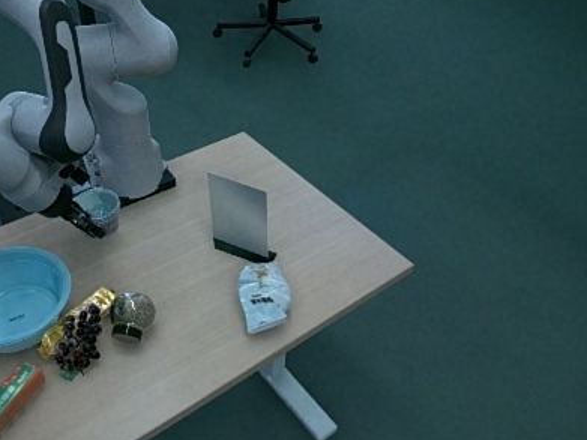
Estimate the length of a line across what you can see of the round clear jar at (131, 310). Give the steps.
Real span: about 8.3 cm
Endpoints: (111, 305), (155, 316)
Span in the image = sqrt((155 - 111)^2 + (316 - 305)^2) = 45 px
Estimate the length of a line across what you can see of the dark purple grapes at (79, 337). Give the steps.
Real span: about 12.2 cm
Endpoints: (72, 379), (85, 310)
Span in the image = sqrt((85 - 72)^2 + (379 - 310)^2) = 70 px
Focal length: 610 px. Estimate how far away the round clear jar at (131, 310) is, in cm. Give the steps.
Distance from the camera = focal length * real span / span in the image = 610 * 8.3 / 45 = 112.5 cm
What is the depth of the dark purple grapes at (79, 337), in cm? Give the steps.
Distance from the camera = focal length * real span / span in the image = 610 * 12.2 / 70 = 106.3 cm
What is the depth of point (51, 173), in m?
1.06
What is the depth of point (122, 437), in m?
1.00
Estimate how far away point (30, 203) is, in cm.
105.7
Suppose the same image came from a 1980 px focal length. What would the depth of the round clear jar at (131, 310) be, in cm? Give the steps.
Distance from the camera = focal length * real span / span in the image = 1980 * 8.3 / 45 = 365.2 cm
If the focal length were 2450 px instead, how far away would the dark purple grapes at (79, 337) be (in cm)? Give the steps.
Distance from the camera = focal length * real span / span in the image = 2450 * 12.2 / 70 = 427.0 cm
